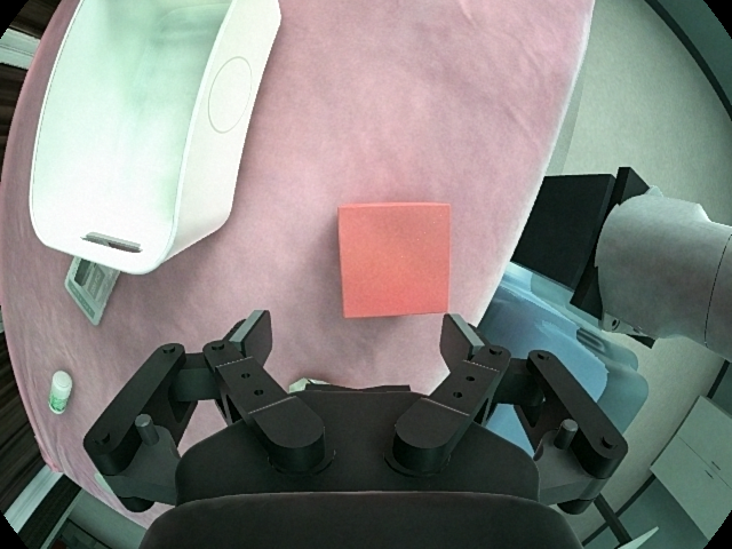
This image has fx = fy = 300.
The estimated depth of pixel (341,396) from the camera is 78 millimeters.
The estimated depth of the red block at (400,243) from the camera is 186 millimeters.
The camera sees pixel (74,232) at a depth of 161 millimeters.
